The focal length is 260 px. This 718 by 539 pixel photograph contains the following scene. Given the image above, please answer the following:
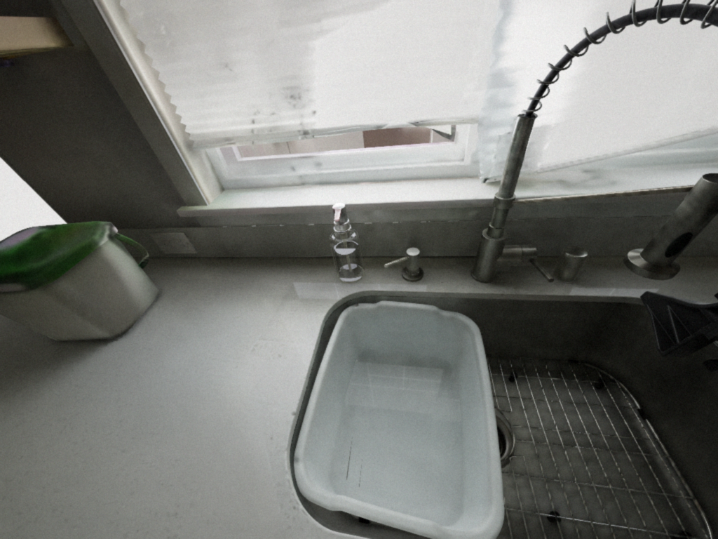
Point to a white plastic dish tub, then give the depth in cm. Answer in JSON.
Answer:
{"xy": [384, 428], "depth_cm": 56.8}

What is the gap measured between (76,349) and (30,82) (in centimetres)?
55.9

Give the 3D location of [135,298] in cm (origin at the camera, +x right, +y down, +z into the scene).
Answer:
(-53.1, 6.9, 62.4)

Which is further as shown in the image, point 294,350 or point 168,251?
point 168,251

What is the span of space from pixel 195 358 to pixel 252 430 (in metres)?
0.211

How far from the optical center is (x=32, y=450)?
0.436 metres

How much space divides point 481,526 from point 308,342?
371 millimetres

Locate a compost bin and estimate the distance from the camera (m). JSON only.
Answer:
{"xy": [98, 293], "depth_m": 0.542}

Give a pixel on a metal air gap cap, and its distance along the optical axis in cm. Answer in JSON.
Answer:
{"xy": [568, 257], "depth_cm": 53.3}

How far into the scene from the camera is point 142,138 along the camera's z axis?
1.889ft

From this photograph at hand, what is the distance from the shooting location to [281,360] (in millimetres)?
506

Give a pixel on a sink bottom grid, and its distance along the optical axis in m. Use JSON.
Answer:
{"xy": [552, 518], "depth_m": 0.460}

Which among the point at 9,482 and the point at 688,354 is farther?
the point at 9,482

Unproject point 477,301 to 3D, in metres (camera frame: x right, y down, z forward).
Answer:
(0.265, 0.071, 0.588)

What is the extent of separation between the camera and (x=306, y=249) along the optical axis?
0.723 metres

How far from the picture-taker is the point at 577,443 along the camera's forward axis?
53.2cm

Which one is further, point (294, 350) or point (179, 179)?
point (179, 179)

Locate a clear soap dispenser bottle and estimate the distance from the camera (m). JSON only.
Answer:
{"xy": [348, 254], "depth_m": 0.579}

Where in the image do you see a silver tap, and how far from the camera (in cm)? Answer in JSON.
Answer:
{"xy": [486, 253], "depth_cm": 54.3}

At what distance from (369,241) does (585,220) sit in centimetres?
46.7

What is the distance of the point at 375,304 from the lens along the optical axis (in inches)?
24.54

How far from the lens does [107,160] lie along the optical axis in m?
0.625

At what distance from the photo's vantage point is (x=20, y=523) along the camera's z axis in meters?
0.365
